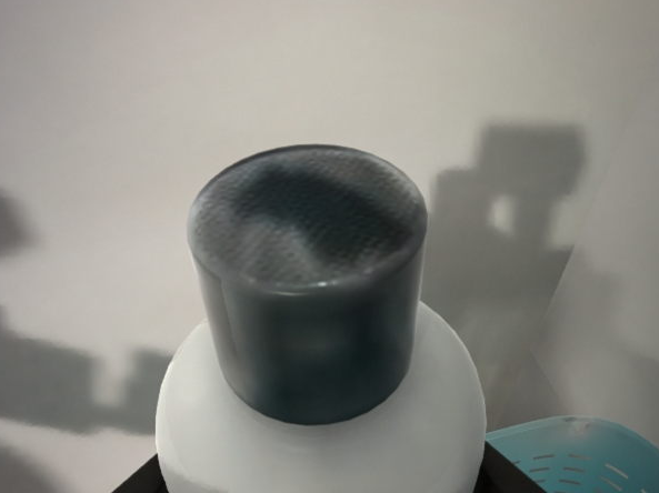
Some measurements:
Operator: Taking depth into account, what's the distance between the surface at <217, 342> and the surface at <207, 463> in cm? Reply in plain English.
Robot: Between the surface at <217, 342> and the surface at <207, 463>, the distance is 1.8 cm.
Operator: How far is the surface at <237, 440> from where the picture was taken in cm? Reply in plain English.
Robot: The photo places the surface at <237, 440> at a depth of 7.6 cm.
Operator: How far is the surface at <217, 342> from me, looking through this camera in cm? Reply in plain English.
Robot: In camera coordinates, the surface at <217, 342> has a depth of 7.0 cm.
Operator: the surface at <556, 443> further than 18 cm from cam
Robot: yep
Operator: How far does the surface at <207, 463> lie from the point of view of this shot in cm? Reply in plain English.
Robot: From the viewpoint of this photo, the surface at <207, 463> is 7.6 cm away.
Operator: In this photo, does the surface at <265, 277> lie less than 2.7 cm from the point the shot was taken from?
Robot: nope
